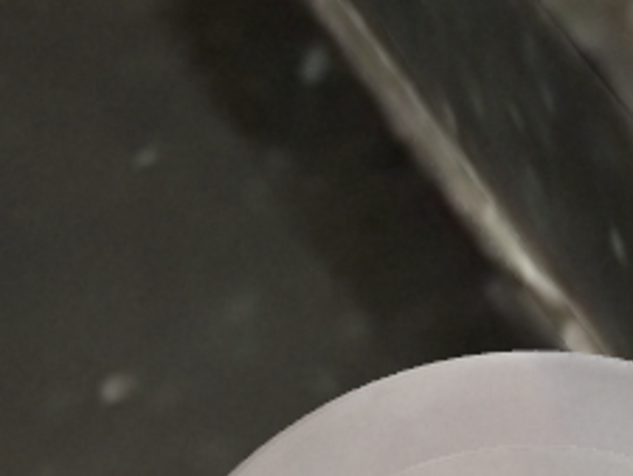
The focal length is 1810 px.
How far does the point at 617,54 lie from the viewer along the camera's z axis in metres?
0.223

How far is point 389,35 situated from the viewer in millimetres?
301

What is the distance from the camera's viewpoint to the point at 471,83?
0.273 m

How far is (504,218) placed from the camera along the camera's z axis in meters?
0.295

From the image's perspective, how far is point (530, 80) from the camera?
9.74 inches

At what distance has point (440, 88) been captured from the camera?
29.0 centimetres

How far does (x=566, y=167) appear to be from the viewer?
0.253 metres

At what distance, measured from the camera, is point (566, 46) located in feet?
0.747

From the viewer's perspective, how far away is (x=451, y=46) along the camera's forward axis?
0.272 meters
